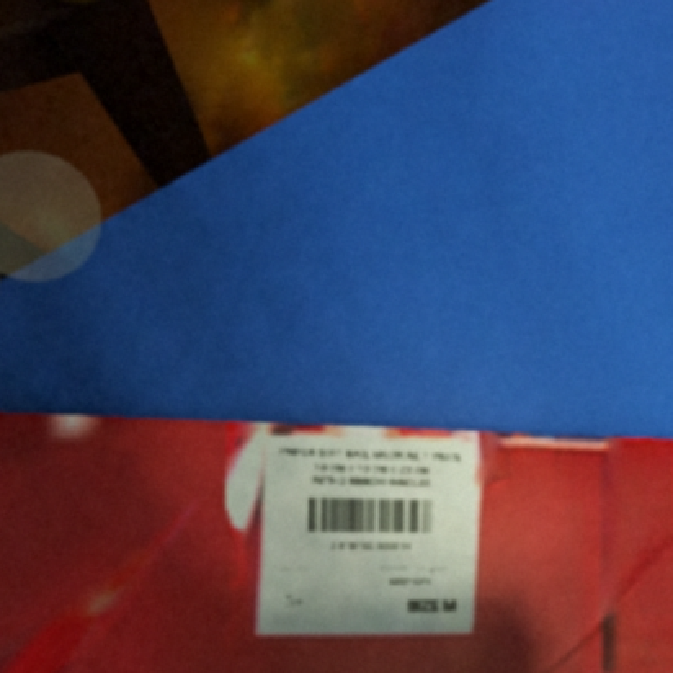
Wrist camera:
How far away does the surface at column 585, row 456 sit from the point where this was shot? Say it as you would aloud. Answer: Twelve centimetres.
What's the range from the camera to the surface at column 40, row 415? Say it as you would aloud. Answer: Twelve centimetres.
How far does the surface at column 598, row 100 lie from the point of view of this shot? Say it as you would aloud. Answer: Fourteen centimetres.
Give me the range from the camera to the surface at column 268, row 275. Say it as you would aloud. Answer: Thirteen centimetres.
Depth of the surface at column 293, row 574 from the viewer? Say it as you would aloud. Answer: Eleven centimetres.
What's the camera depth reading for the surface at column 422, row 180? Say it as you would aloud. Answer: Thirteen centimetres.
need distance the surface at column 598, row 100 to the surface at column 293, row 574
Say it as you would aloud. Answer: Thirteen centimetres.
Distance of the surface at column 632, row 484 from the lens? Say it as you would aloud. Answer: Twelve centimetres.
